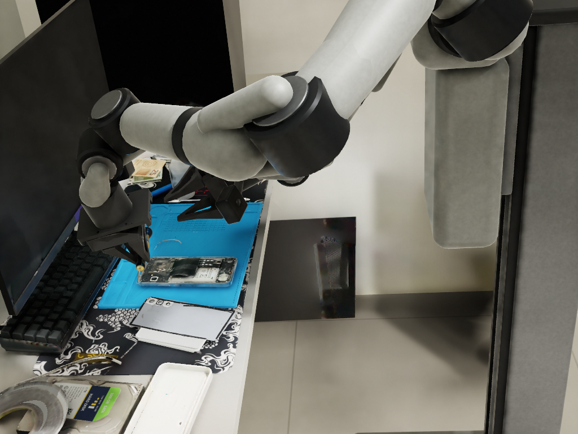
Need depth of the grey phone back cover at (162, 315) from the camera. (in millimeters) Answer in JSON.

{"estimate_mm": 1210}

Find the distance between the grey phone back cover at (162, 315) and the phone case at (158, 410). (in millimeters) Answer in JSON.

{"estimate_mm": 198}

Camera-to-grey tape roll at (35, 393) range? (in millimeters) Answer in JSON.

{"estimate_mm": 1068}

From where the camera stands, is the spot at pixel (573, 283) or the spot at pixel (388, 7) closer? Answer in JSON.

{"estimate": "spot at pixel (388, 7)"}

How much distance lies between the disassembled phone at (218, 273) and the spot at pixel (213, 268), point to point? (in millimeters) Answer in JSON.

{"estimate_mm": 19}

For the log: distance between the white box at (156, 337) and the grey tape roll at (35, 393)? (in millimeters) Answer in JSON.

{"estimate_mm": 193}

